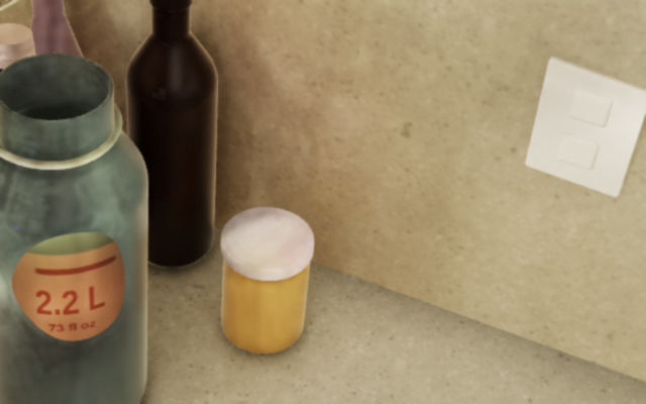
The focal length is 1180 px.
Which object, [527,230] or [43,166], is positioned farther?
[527,230]

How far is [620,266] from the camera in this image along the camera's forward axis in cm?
87.3

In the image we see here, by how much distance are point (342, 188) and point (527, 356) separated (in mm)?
199

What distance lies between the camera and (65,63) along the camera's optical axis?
73.1cm

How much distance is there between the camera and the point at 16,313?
75.7cm

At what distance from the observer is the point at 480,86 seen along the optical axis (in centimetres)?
82.8

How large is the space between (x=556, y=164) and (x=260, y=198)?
263 millimetres

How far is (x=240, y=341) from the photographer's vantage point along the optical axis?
0.914 metres

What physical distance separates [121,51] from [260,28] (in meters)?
0.135

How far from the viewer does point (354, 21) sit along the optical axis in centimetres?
83.8

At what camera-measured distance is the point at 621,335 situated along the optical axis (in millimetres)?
913

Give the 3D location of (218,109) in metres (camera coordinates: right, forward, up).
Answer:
(-0.083, 0.941, 0.074)

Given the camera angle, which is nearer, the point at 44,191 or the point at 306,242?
the point at 44,191

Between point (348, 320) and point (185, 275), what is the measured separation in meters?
0.141

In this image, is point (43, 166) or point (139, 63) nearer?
point (43, 166)

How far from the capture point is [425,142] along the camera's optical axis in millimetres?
878

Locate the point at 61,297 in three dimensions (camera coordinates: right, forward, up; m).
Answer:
(-0.164, 0.740, -0.060)
